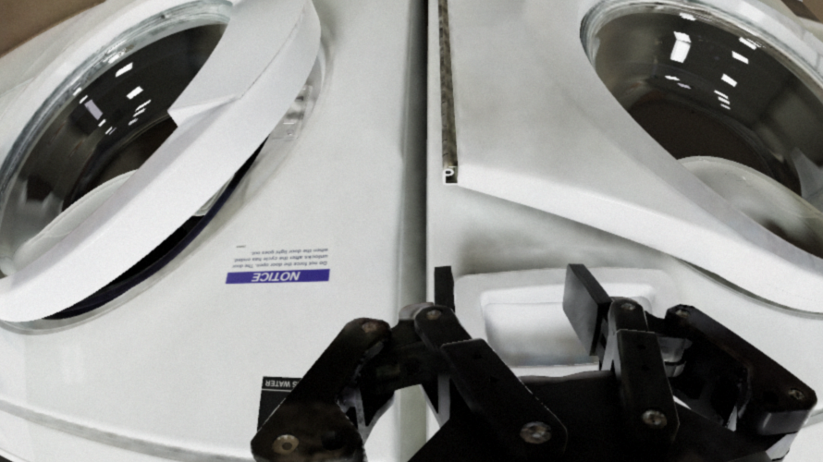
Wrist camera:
- Could you tell me how far to the left or right the point at column 58, row 313 is from the fingers?
- Left: 412mm.
- Give the two-axis move, ignoring depth, that centers the gripper on the point at column 549, row 120.
- Right: 48mm, up: 61mm.
- In this wrist-cam shot, is the point at column 225, row 146 on the left or the right side of the fingers?
- Left.
- Is the point at column 225, row 146 beyond where the jaws end up after a 200mm advance along their pointing direction?
- No.
- Need the vertical delta between the gripper's pointing axis and the point at column 58, row 313 in tool coordinates.
- Down: 90mm.
